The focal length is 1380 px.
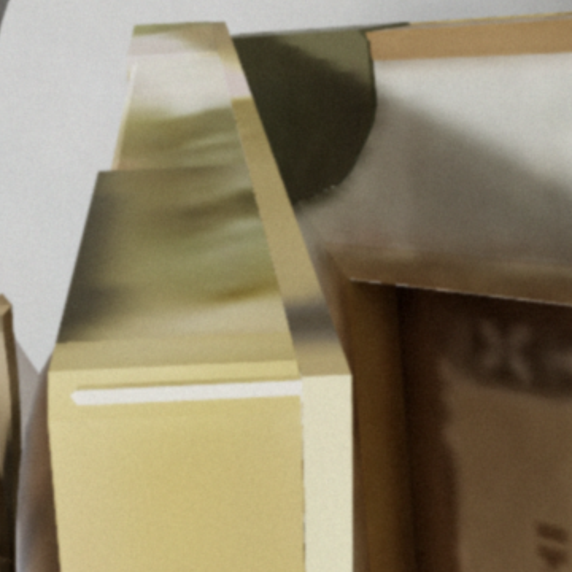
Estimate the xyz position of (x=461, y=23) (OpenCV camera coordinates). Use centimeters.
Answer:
(2.8, -4.2, 22.9)

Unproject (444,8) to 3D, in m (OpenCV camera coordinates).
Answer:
(0.032, -0.056, 0.287)

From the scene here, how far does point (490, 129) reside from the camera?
21.8 cm

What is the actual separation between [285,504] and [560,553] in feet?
0.59

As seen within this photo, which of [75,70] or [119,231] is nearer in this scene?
[119,231]

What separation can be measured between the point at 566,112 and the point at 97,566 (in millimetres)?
151

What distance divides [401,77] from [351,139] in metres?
0.01

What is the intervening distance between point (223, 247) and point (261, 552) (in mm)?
27

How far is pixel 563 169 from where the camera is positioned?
8.28 inches

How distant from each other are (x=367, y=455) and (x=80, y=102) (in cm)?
15.2

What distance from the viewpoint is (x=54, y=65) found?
364 mm

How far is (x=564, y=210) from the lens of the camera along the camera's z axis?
21.2 cm

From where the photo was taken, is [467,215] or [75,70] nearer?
[467,215]

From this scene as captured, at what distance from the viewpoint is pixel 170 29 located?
0.23 meters

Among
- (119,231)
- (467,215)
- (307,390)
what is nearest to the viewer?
(307,390)

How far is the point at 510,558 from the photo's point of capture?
9.80 inches

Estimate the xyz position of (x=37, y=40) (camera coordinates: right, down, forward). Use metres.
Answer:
(-0.066, -0.065, 0.366)

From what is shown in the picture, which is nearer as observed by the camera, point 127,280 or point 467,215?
point 127,280

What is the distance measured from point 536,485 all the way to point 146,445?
18.0 centimetres

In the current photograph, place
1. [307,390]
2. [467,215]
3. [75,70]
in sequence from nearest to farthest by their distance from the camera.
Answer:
[307,390], [467,215], [75,70]

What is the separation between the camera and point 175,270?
88mm

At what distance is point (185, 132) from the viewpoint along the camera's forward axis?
0.458 ft

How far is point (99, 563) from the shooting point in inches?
2.83
